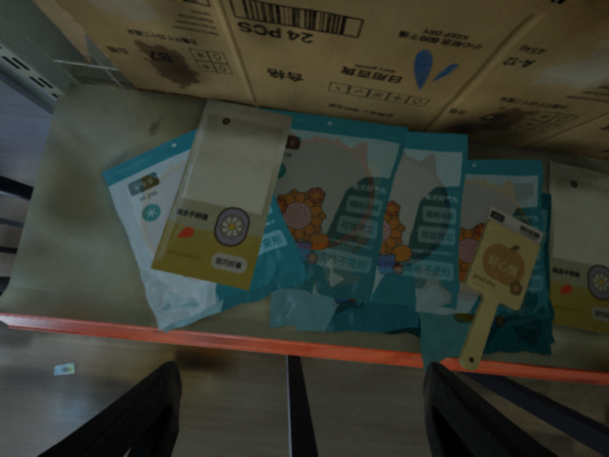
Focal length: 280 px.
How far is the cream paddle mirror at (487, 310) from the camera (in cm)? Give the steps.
True size ≈ 19.9 cm
Edge pixels: (466, 368), (521, 219)
Size in pixels = √((521 − 466)² + (368 − 219)²) = 159 px
Distance = focal length × true size / size in pixels = 280 × 19.9 / 159 = 35.0 cm
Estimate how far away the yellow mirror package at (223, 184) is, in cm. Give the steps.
True size ≈ 22.7 cm
Edge pixels: (200, 279), (243, 105)
Size in pixels = √((243 − 200)² + (279 − 105)²) = 179 px
Distance = focal length × true size / size in pixels = 280 × 22.7 / 179 = 35.5 cm
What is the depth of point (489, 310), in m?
0.342
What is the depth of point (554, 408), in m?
0.662
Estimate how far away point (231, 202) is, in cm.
34.3
